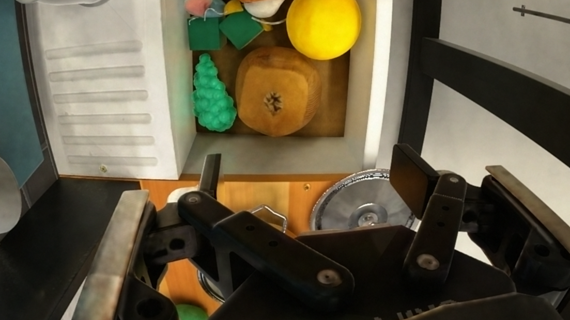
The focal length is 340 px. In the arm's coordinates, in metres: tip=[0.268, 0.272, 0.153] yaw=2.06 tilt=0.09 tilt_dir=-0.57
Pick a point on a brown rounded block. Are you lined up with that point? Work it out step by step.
Brown rounded block: pixel (277, 76)
Where the gripper would land: (293, 94)
Error right in the picture ≈ -0.012 m
Error up in the picture ≈ 0.014 m
Picture right, in the arm's axes = (cos(yaw), sin(yaw)) = (cos(2.06), sin(2.06)) = (-0.470, 0.883)
Picture up, in the arm's axes = (-sin(yaw), cos(yaw)) = (-0.883, -0.470)
Move = error right * picture right + error up * picture up = -0.012 * (-0.470, 0.883) + 0.014 * (-0.883, -0.470) = (-0.007, -0.017) m
Goal = tip + move = (0.268, 0.272) + (-0.007, -0.017) = (0.261, 0.255) m
Length of the move = sqrt((-0.007)^2 + (-0.017)^2) = 0.018 m
Lined up (within 0.02 m)? 0.018 < 0.02, so yes
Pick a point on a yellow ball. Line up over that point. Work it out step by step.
Yellow ball: pixel (313, 28)
Where the gripper would land: (293, 94)
Error right in the picture ≈ 0.015 m
Error up in the picture ≈ 0.052 m
Picture right, in the arm's axes = (cos(yaw), sin(yaw)) = (cos(2.06), sin(2.06)) = (-0.470, 0.883)
Picture up, in the arm's axes = (-sin(yaw), cos(yaw)) = (-0.883, -0.470)
Move = error right * picture right + error up * picture up = 0.015 * (-0.470, 0.883) + 0.052 * (-0.883, -0.470) = (-0.053, -0.011) m
Goal = tip + move = (0.268, 0.272) + (-0.053, -0.011) = (0.215, 0.261) m
Length of the move = sqrt((-0.053)^2 + (-0.011)^2) = 0.054 m
Lined up before the move (within 0.02 m)? 0.054 >= 0.02, so no
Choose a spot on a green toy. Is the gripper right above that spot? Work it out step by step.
Green toy: pixel (206, 108)
Where the gripper would land: (293, 94)
Error right in the picture ≈ -0.077 m
Error up in the picture ≈ -0.024 m
Picture right, in the arm's axes = (cos(yaw), sin(yaw)) = (cos(2.06), sin(2.06)) = (-0.470, 0.883)
Picture up, in the arm's axes = (-sin(yaw), cos(yaw)) = (-0.883, -0.470)
Move = error right * picture right + error up * picture up = -0.077 * (-0.470, 0.883) + (-0.024) * (-0.883, -0.470) = (0.057, -0.057) m
Goal = tip + move = (0.268, 0.272) + (0.057, -0.057) = (0.325, 0.215) m
Length of the move = sqrt(0.057^2 + (-0.057)^2) = 0.081 m
Lined up (within 0.02 m)? 0.081 >= 0.02, so no
